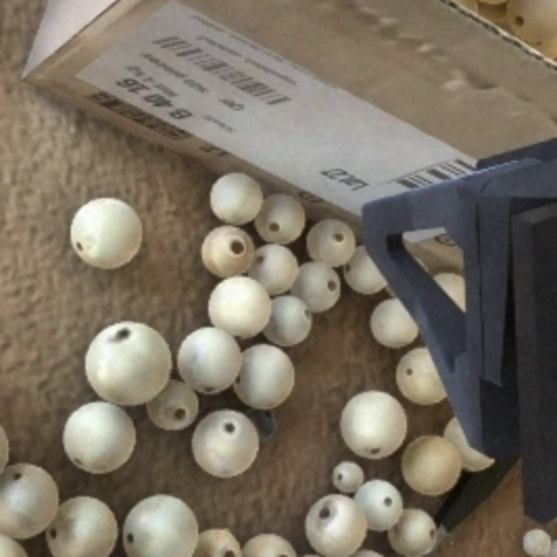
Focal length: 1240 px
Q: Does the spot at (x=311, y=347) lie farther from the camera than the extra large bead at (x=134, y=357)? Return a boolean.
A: True
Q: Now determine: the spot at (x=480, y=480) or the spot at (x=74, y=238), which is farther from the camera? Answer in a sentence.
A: The spot at (x=480, y=480) is the more distant one.
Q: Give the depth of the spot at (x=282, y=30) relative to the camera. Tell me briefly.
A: About 37.6 centimeters.
